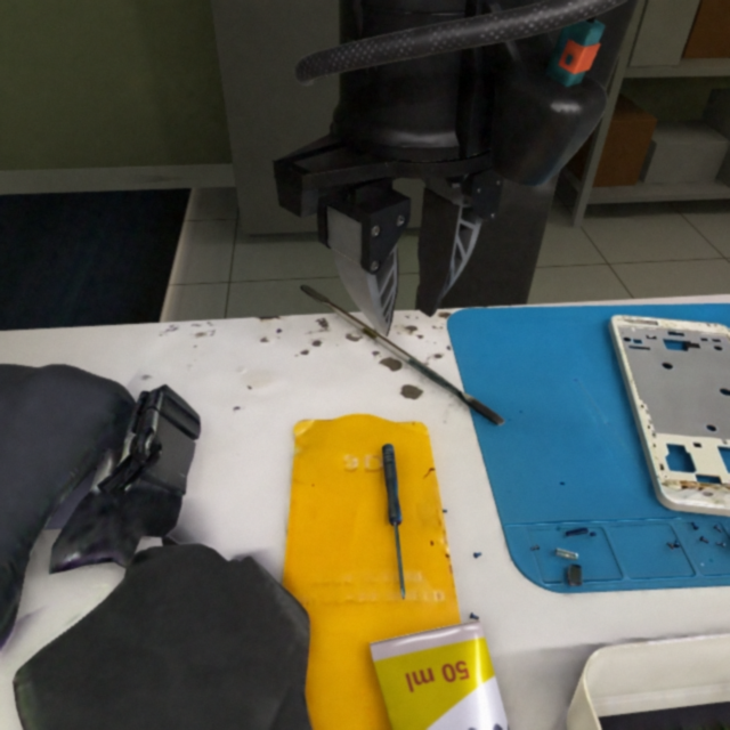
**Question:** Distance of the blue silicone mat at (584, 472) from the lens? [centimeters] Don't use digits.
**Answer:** thirty centimetres

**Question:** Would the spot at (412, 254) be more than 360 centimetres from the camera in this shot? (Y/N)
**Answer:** N

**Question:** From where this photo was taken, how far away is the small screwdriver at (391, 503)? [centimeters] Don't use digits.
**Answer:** twenty-seven centimetres

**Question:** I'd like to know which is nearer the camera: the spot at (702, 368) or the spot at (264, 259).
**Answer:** the spot at (702, 368)

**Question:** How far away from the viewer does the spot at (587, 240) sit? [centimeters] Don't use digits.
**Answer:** two hundred nine centimetres

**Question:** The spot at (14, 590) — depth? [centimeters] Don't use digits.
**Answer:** twenty-three centimetres

